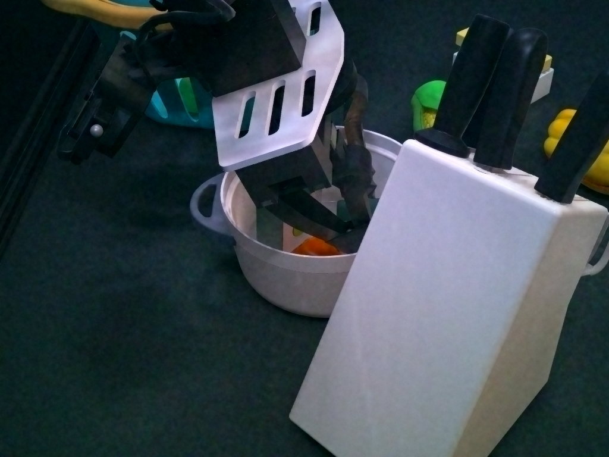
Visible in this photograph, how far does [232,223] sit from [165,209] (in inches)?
4.67

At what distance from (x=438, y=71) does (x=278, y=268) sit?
0.302 meters

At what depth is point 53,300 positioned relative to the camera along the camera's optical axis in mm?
414

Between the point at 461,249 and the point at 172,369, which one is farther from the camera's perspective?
the point at 172,369

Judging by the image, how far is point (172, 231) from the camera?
0.454 metres

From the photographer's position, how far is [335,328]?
304mm

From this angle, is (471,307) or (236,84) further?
(236,84)

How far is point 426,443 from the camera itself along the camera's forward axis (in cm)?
27.9

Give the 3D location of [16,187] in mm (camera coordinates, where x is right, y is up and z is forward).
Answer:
(-191, 27, 469)

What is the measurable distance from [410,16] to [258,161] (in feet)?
1.424

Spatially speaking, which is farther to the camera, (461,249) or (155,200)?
(155,200)

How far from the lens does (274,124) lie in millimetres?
331

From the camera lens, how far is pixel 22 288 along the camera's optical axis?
422mm

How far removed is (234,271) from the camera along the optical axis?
0.425 metres

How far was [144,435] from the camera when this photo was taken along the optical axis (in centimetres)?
34.4

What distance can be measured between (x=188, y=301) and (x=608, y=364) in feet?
0.750

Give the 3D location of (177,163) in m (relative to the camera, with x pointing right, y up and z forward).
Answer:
(-0.091, 0.046, 0.509)

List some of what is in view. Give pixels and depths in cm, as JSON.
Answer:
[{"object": "black kitchen utensil", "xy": [471, 69], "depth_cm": 27.2}, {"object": "white knife block", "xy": [421, 306], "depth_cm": 27.9}, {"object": "kitchen knife", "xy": [530, 48], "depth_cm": 26.1}]
